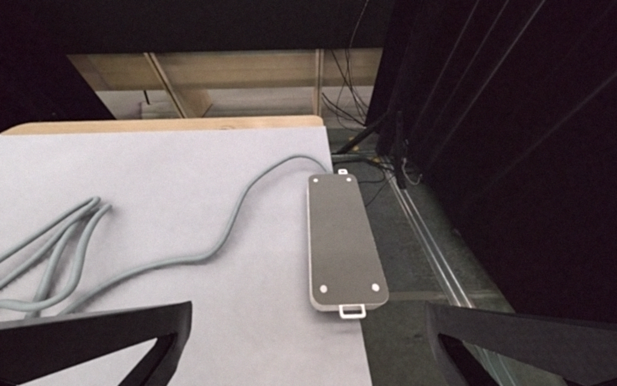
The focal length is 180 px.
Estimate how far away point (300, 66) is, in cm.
136.1
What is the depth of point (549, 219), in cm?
58.1
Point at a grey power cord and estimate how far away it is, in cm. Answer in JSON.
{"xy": [65, 231], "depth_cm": 22.5}
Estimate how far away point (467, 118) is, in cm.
86.5
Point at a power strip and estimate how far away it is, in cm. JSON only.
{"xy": [337, 221], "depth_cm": 21.0}
